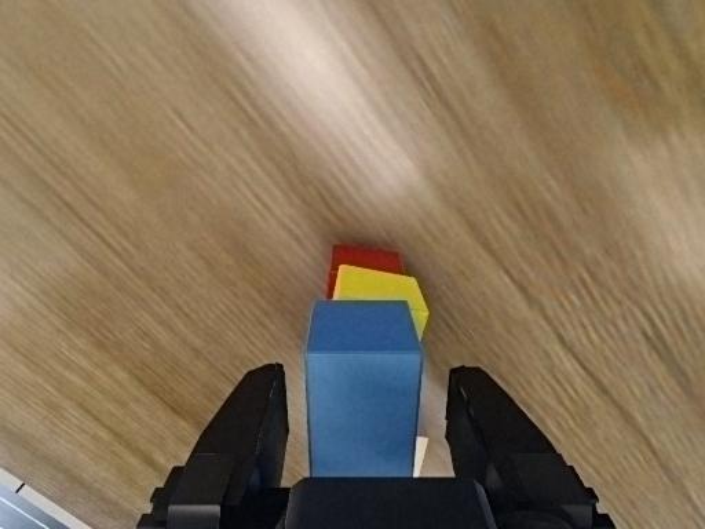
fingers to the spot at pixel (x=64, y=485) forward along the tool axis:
7 cm.
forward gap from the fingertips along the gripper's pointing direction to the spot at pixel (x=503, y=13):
7 cm.
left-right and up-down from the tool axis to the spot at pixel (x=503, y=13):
5 cm to the right; 12 cm up.
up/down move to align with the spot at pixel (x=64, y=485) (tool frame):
12 cm down.
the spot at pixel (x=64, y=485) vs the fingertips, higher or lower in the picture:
Lower.
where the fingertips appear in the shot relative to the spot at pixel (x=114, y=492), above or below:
Above.
